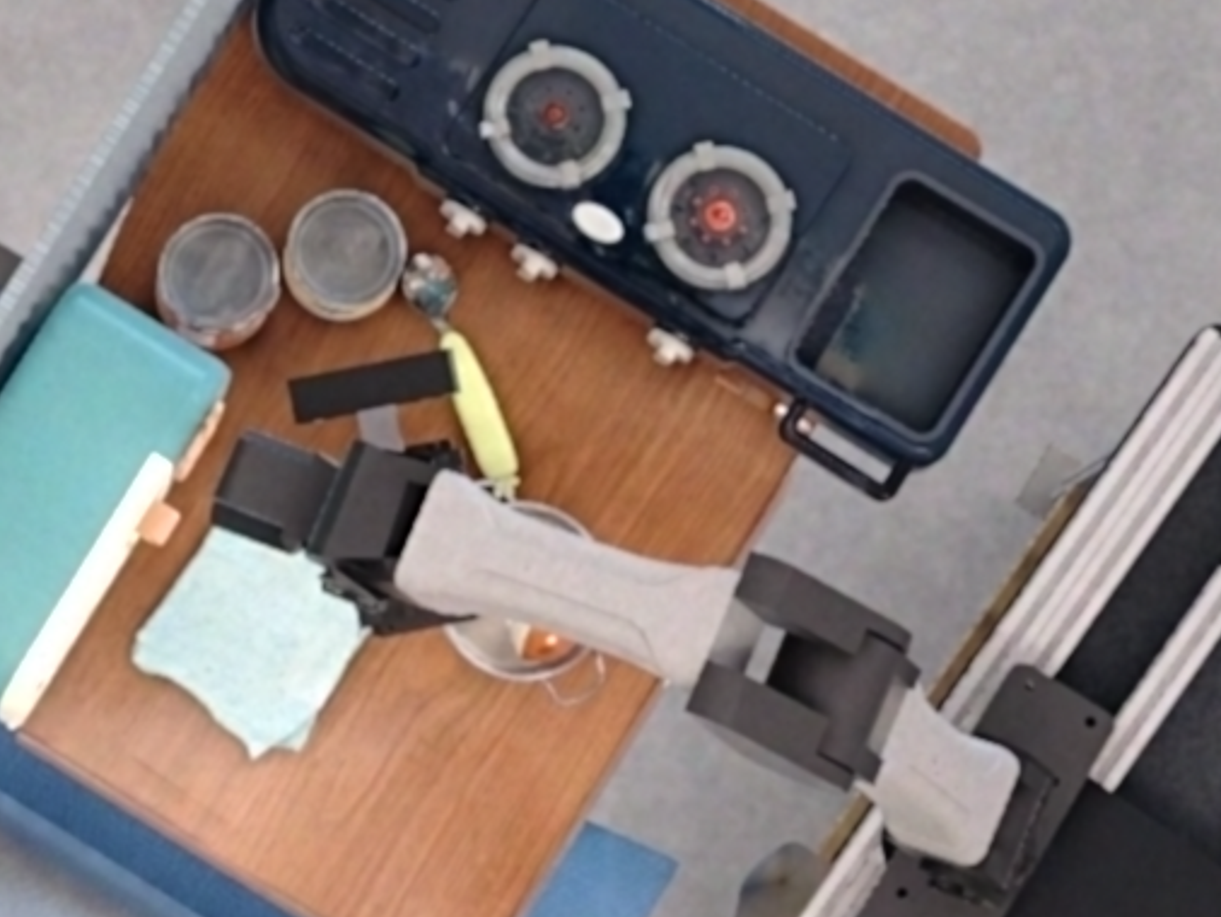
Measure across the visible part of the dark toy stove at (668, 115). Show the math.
Actual span ~ 18.0 cm
Endpoints: (568, 277), (735, 9)
Apparent span = sqrt((735 - 568)**2 + (277 - 9)**2) = 316 px
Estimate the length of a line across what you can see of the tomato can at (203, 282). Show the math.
Actual span ~ 6.8 cm
Endpoints: (157, 282), (277, 282)
Apparent span = 277 - 157 = 120 px
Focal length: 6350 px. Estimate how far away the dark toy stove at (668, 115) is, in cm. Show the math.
Distance from the camera = focal length * actual span / apparent span = 6350 * 18.0 / 316 = 361.7 cm
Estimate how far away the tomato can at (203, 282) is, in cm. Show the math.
Distance from the camera = focal length * actual span / apparent span = 6350 * 6.8 / 120 = 359.8 cm
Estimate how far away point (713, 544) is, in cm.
364.4
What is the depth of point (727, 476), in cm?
364.7
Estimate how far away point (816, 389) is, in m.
3.607
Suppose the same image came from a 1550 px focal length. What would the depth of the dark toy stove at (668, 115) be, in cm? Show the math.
Distance from the camera = focal length * actual span / apparent span = 1550 * 18.0 / 316 = 88.3 cm
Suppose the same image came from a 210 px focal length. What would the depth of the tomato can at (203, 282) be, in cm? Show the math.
Distance from the camera = focal length * actual span / apparent span = 210 * 6.8 / 120 = 11.9 cm
